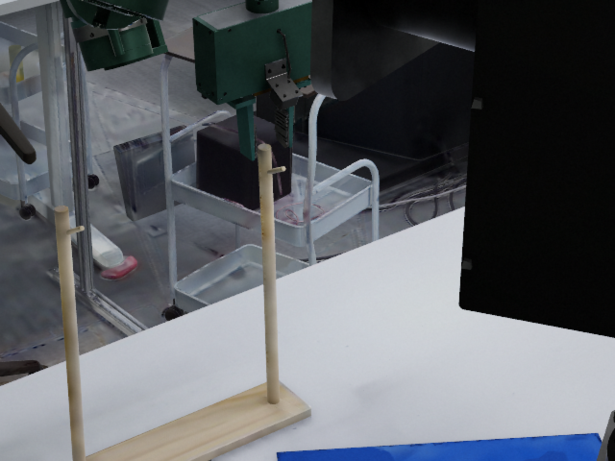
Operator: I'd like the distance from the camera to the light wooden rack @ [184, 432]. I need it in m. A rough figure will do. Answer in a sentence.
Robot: The depth of the light wooden rack @ [184, 432] is 1.9 m.
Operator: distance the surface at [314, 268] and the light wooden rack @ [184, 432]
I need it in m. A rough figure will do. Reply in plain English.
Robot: Straight-line distance, the surface at [314, 268] to the light wooden rack @ [184, 432]: 0.4 m.
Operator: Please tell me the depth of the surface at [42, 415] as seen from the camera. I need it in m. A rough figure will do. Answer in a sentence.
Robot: Measured from the camera, the surface at [42, 415] is 2.0 m away.
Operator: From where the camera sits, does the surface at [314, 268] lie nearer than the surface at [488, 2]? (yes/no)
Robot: No
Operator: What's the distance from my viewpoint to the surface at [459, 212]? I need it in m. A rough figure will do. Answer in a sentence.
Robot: Relative to the camera, the surface at [459, 212] sits at a depth of 2.4 m.
